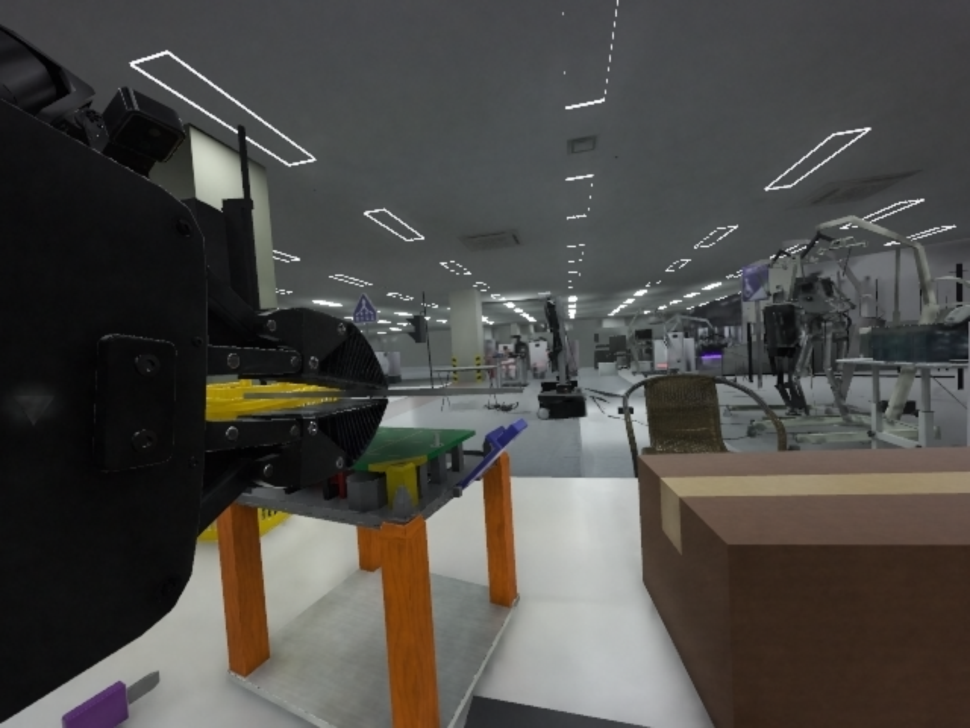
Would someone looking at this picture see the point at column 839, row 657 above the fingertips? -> No.
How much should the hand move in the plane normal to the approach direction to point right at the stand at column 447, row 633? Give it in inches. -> It's 1.0 inches to the right and 7.3 inches down.
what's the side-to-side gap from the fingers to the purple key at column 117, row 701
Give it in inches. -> 6.7 inches to the left, more or less.
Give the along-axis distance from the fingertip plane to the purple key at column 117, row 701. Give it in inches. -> 0.9 inches or so.
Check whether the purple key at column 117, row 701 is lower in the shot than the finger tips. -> Yes.
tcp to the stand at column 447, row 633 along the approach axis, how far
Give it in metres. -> Something like 0.099 metres.
